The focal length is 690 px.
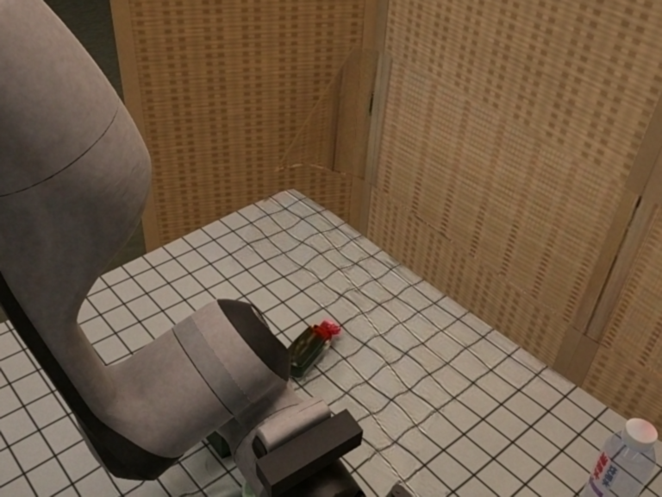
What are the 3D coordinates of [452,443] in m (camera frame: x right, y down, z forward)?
(0.154, 0.249, 0.882)

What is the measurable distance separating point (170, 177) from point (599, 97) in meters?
0.873

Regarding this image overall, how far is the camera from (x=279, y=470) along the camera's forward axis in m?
0.556

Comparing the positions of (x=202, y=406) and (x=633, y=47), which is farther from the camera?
(x=633, y=47)

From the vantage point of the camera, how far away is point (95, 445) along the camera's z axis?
555mm

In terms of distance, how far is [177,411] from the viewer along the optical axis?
0.564 m

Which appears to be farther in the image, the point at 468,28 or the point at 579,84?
the point at 468,28

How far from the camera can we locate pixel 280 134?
147.9cm

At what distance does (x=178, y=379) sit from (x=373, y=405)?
0.412 metres

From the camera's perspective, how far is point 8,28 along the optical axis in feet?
1.202

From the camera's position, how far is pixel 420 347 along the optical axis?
3.323 feet

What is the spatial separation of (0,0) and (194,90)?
1.029 meters

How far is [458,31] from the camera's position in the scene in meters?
1.205

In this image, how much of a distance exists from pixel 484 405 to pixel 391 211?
687 mm

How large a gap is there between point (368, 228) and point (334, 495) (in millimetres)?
1100

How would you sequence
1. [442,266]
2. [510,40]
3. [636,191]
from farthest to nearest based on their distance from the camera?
1. [442,266]
2. [510,40]
3. [636,191]

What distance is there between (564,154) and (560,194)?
68mm

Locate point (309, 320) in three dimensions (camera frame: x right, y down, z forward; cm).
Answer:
(-3.2, 10.9, 104.6)

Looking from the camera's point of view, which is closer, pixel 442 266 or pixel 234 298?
pixel 234 298

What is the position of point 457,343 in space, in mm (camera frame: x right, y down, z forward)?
(187, 141, 1023)

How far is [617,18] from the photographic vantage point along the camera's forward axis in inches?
37.43

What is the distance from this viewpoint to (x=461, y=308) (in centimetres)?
108.5

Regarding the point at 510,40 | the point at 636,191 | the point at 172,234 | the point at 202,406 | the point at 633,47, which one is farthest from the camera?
the point at 172,234
